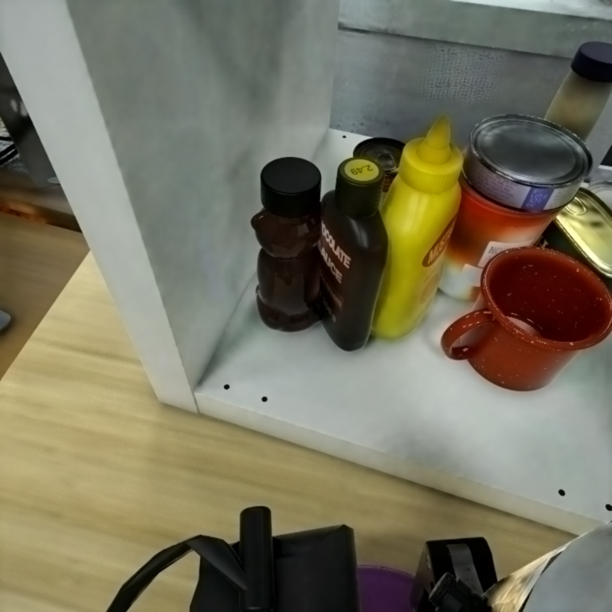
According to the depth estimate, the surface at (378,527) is 359 millimeters from the camera.
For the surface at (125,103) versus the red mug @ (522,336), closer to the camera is the surface at (125,103).
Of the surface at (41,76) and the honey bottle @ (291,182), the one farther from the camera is the honey bottle @ (291,182).
